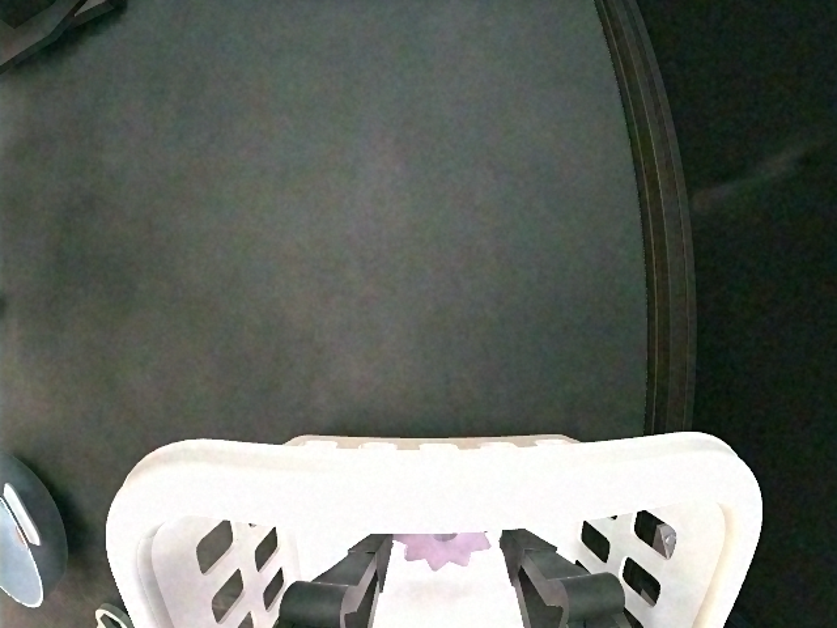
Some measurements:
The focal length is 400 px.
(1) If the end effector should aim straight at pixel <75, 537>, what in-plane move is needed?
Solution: Left 10.4 inches, then down 2.3 inches
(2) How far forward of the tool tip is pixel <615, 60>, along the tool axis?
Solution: 1.0 inches
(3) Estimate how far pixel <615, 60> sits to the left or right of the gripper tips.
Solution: Right 4.3 inches
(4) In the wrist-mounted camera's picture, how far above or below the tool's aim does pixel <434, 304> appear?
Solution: Up 4.3 inches
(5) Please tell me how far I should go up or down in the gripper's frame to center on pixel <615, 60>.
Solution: Up 10.3 inches
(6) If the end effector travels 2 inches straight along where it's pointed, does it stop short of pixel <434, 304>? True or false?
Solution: False
